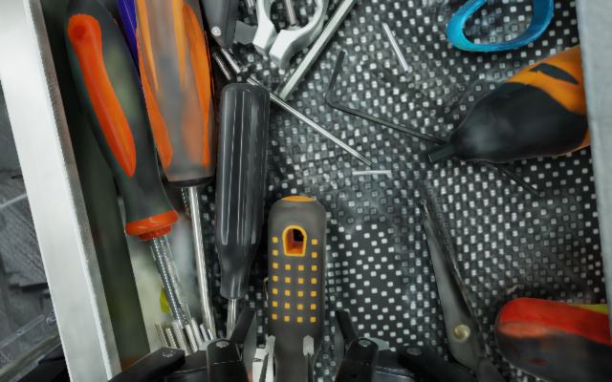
Q: What depth does the camera see the orange grey screwdriver at (177,100) at?
A: 167 mm
Q: Please identify which of the red black screwdriver at (93,58) and pixel (392,264) is nearest the camera.
A: the red black screwdriver at (93,58)
Q: Estimate how far from the lens pixel (468,102) is.
A: 195 mm
Q: which is nearer, pixel (561,277) or pixel (201,53)
A: pixel (201,53)
